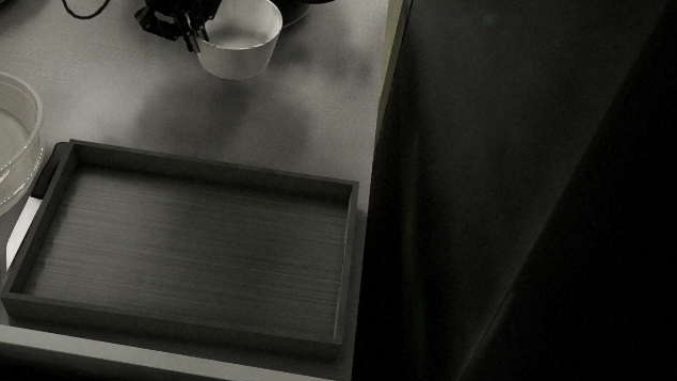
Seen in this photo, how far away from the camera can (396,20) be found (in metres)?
2.865

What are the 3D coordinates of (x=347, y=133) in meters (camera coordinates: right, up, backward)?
(0.012, 0.082, -1.142)

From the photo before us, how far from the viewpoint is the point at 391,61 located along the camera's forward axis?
1.444 meters

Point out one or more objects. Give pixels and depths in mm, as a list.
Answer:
- tray [71, 263]: 937 mm

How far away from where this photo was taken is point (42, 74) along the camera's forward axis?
1.145 meters

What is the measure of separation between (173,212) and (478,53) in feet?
1.422

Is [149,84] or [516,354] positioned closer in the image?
[516,354]

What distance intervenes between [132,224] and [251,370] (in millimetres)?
293

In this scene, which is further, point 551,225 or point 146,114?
point 146,114

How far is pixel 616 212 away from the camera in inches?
22.38

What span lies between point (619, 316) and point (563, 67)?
23.8 cm

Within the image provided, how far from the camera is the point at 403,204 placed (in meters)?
1.185

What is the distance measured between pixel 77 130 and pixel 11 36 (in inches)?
8.89

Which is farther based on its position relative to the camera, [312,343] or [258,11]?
[258,11]

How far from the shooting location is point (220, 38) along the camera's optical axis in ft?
3.778

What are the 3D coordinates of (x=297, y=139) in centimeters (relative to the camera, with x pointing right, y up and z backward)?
(-5.8, 7.3, -112.3)

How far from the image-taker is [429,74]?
1078 mm

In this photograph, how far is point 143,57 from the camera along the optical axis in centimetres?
119.5
